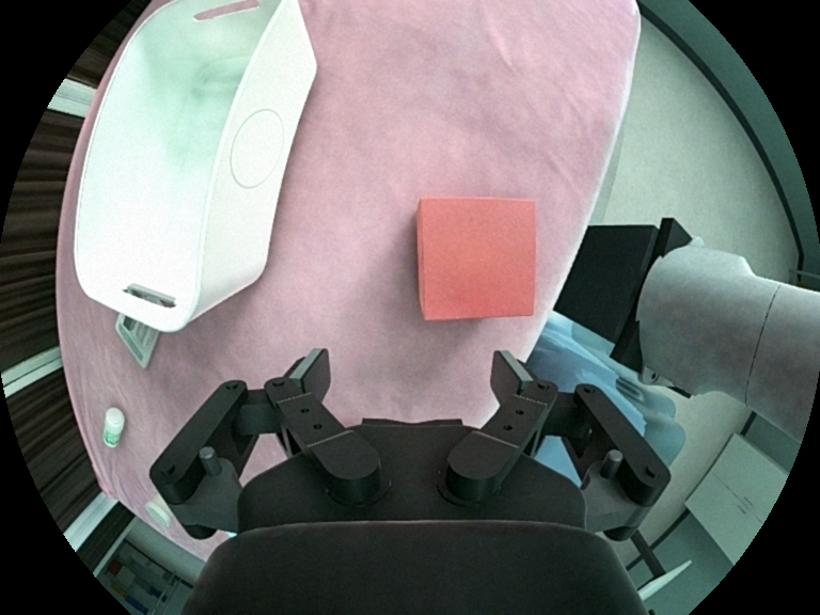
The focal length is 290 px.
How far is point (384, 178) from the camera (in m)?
0.213
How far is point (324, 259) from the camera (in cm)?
22.8
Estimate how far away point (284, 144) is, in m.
0.182
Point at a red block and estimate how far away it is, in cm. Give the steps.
Location: (482, 272)
Edge pixels: (476, 197), (476, 317)
Apparent size = 317 - 197 = 120 px
True size ≈ 7.2 cm
Distance = focal length · true size / apparent size = 290 · 7.2 / 120 = 17.4 cm
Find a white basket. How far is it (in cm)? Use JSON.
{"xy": [173, 174], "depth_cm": 19.9}
